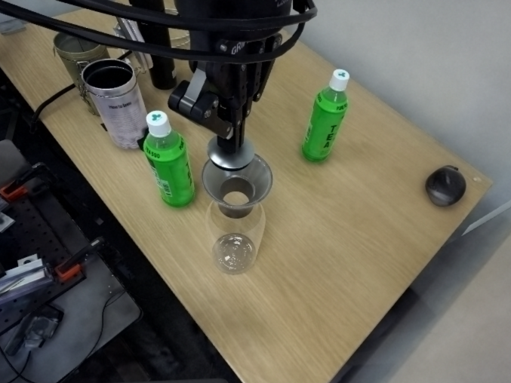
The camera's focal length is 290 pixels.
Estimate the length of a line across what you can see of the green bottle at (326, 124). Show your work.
True size ≈ 6.6 cm
Edge pixels: (309, 119), (338, 129)
Size in pixels = sqrt((338 - 309)^2 + (129 - 119)^2) = 31 px
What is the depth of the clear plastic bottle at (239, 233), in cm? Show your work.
True size ≈ 8.0 cm
Edge pixels: (206, 231), (262, 235)
Size in pixels = sqrt((262 - 206)^2 + (235 - 231)^2) = 56 px
Depth = focal length * true size / size in pixels = 290 * 8.0 / 56 = 41.4 cm
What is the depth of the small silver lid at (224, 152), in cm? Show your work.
True size ≈ 4.9 cm
Edge pixels: (207, 152), (254, 154)
Size in pixels = sqrt((254 - 207)^2 + (154 - 152)^2) = 47 px
Depth = focal length * true size / size in pixels = 290 * 4.9 / 47 = 30.2 cm
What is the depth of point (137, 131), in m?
0.604
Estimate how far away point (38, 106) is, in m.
0.665
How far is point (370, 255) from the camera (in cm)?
58.6
